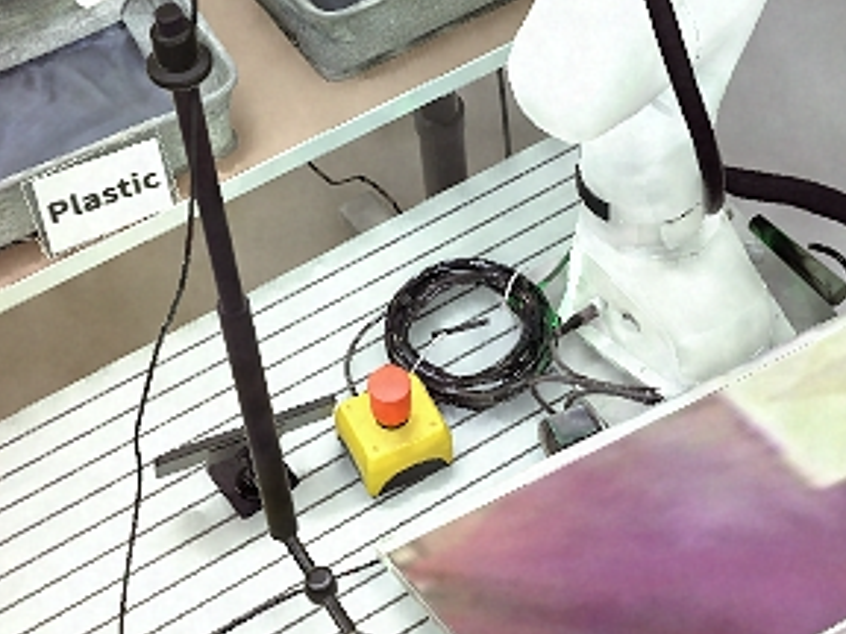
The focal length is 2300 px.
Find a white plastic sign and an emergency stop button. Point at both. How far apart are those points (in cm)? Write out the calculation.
White plastic sign: pixel (83, 215), depth ≈ 194.2 cm
Emergency stop button: pixel (386, 459), depth ≈ 193.0 cm
Offset in the image plane ≈ 32.8 cm
Depth offset = 194.2 − 193.0 = 1.2 cm
Distance = √(offset in the image plane² + depth offset²) = √(32.8² + 1.2²) = 32.8 cm
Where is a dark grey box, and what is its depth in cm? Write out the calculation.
Position in the image: (553, 432)
Edges: (541, 440), (596, 413)
Size in pixels = √((596 − 541)² + (440 − 413)²) = 61 px
Physical size ≈ 5.3 cm
Depth = focal length × physical size / size in pixels = 2300 × 5.3 / 61 = 199.8 cm
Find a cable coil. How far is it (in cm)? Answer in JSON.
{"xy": [480, 271], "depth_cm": 207.9}
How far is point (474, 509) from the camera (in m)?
1.89
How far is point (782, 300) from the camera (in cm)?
209.5
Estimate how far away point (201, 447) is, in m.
1.86
